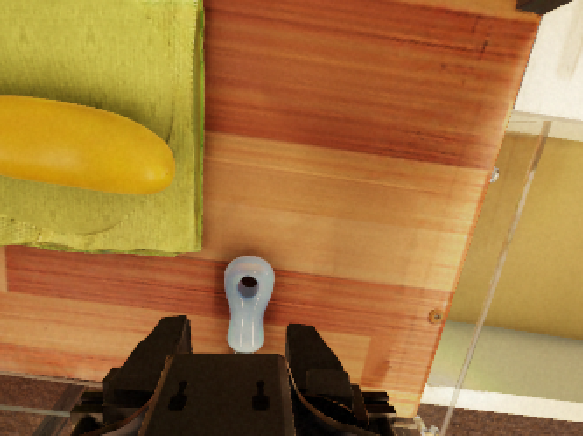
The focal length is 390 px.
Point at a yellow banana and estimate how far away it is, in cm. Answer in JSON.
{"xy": [149, 167], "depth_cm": 13.1}
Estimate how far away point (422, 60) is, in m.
0.160
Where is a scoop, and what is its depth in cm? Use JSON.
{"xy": [249, 305], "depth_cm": 17.2}
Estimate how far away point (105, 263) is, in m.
0.187
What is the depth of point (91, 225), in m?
0.175
